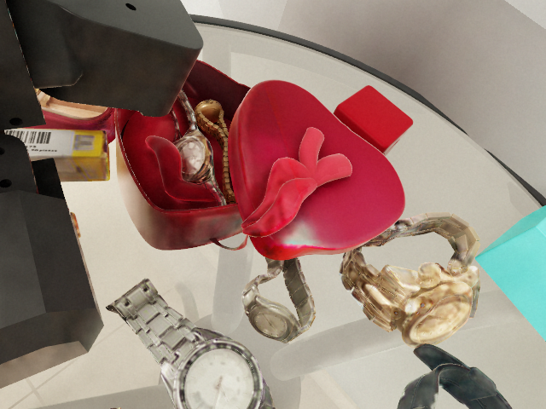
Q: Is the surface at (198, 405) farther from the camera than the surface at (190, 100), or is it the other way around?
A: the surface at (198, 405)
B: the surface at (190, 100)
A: B
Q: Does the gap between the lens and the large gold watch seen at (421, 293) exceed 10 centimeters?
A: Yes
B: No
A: A
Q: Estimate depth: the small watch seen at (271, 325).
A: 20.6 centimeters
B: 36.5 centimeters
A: A
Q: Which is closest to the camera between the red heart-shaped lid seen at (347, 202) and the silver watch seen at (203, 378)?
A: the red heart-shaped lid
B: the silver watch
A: B
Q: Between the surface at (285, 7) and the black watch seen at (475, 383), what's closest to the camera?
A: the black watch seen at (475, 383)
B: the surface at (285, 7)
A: A
